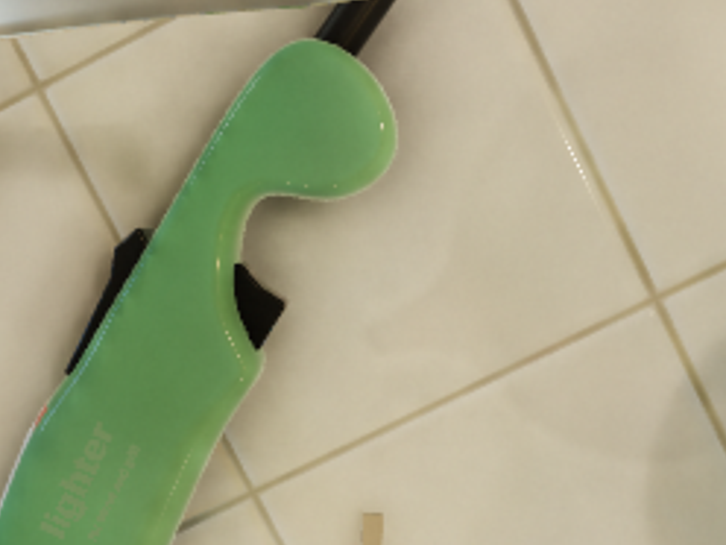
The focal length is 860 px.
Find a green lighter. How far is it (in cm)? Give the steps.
Position in the image: (162, 300)
Opposite edges: (96, 305), (251, 386)
Size in pixels = sqrt((251 - 96)^2 + (386 - 305)^2) = 175 px
Physical size: about 4.0 cm
Distance from the camera = focal length * physical size / size in pixels = 860 * 4.0 / 175 = 19.7 cm
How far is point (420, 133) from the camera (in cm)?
20.7
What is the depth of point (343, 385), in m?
0.21
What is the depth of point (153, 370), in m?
0.19
